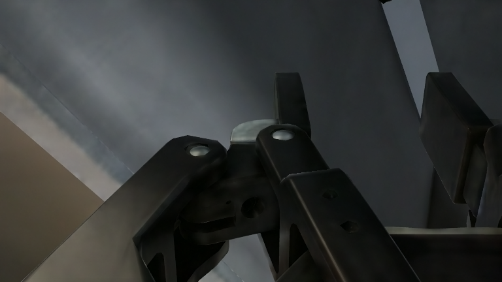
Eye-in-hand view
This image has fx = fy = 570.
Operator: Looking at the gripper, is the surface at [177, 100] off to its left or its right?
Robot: left
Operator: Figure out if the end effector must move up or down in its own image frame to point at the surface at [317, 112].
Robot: down
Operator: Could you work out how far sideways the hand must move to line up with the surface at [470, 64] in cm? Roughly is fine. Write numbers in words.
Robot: right by thirteen centimetres
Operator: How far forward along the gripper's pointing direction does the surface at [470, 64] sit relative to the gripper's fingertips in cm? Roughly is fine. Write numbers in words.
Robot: twenty-five centimetres
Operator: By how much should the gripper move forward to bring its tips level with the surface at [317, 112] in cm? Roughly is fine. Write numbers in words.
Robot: twelve centimetres
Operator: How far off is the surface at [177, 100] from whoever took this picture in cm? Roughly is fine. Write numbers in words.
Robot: twenty centimetres
